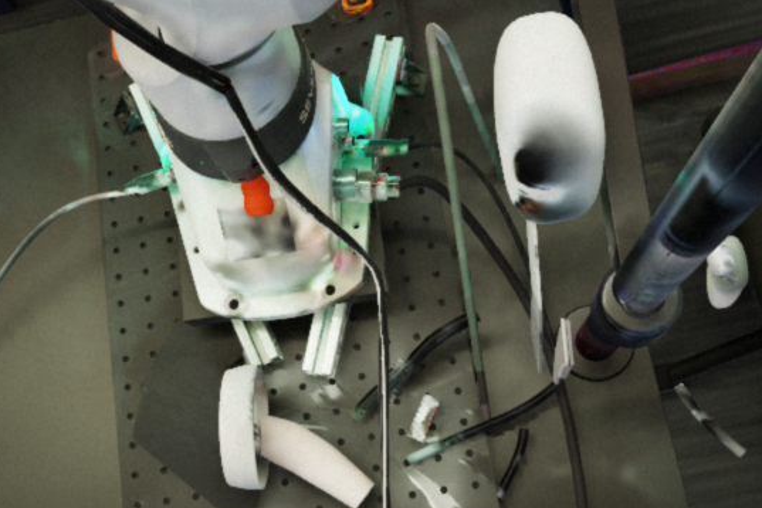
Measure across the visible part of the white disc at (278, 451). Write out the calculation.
Real size ≈ 7.1 cm
Edge pixels: (241, 487), (304, 427)
Size in pixels = √((304 − 241)² + (487 − 427)²) = 87 px
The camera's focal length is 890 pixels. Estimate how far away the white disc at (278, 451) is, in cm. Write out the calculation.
Distance = focal length × real size ÷ size in pixels = 890 × 7.1 ÷ 87 = 72.6 cm
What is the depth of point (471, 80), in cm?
80.7
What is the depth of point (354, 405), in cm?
73.8
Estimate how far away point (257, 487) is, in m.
0.677
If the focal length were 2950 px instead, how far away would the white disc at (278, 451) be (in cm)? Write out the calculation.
Distance = focal length × real size ÷ size in pixels = 2950 × 7.1 ÷ 87 = 240.7 cm
